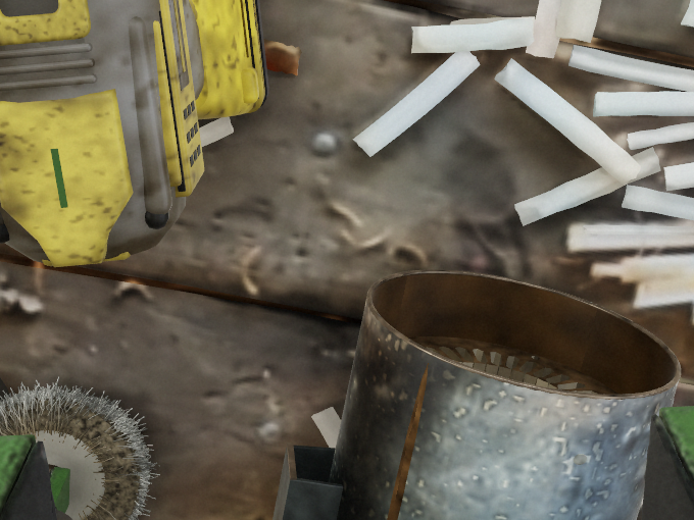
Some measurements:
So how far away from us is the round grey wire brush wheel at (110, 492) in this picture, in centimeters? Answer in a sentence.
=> The round grey wire brush wheel at (110, 492) is at a depth of 50.1 cm.
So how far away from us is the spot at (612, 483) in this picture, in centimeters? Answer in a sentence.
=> The spot at (612, 483) is at a depth of 37.7 cm.
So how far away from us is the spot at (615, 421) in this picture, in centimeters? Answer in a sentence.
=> The spot at (615, 421) is at a depth of 36.5 cm.
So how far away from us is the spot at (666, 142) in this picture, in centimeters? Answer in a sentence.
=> The spot at (666, 142) is at a depth of 46.1 cm.
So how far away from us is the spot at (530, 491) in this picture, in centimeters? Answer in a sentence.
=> The spot at (530, 491) is at a depth of 36.7 cm.
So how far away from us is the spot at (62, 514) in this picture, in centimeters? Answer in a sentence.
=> The spot at (62, 514) is at a depth of 46.2 cm.
